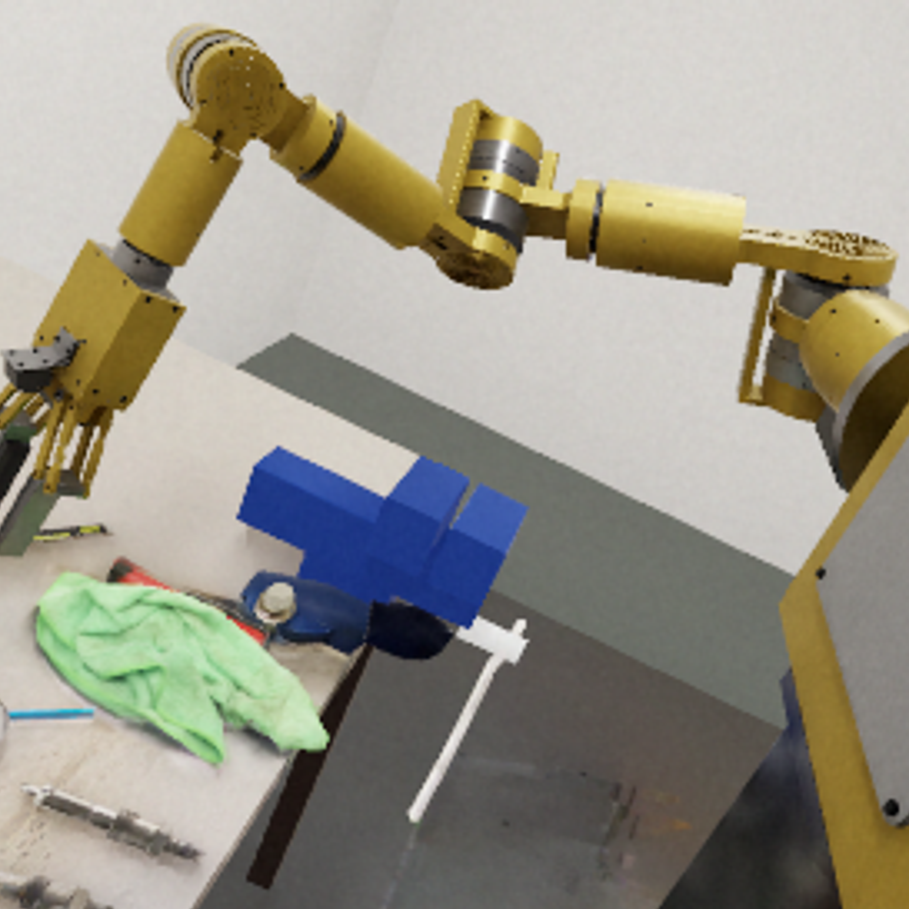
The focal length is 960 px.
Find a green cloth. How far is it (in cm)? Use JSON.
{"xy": [218, 677], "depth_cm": 82.4}
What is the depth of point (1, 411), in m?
0.740
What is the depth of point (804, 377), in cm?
88.5
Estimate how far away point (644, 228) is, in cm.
85.0
